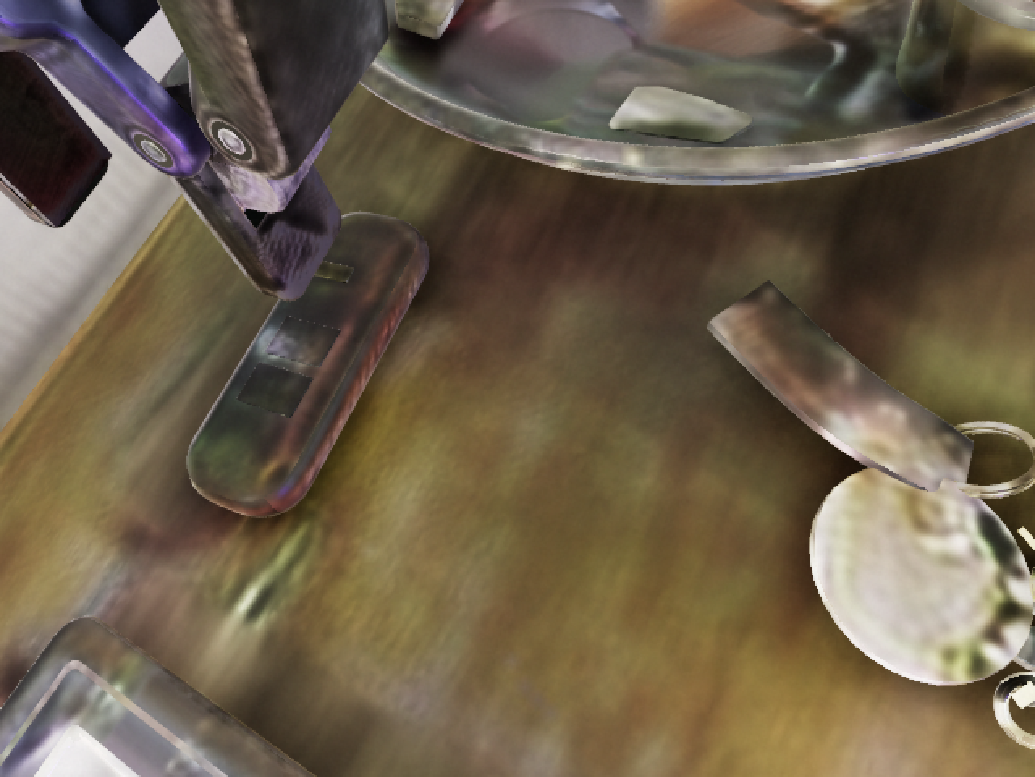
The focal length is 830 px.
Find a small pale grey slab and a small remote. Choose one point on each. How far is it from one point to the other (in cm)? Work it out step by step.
Small pale grey slab: pixel (701, 120), depth ≈ 21.9 cm
Small remote: pixel (366, 274), depth ≈ 22.7 cm
Difference across the image ≈ 9.8 cm
Depth difference = 22.7 - 21.9 = 0.8 cm
Total distance = sqrt(difference across the image^2 + depth difference^2) = sqrt(9.8^2 + 0.8^2) = 9.8 cm
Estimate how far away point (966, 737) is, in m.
0.15
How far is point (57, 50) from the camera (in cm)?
10.2
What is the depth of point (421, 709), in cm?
18.0
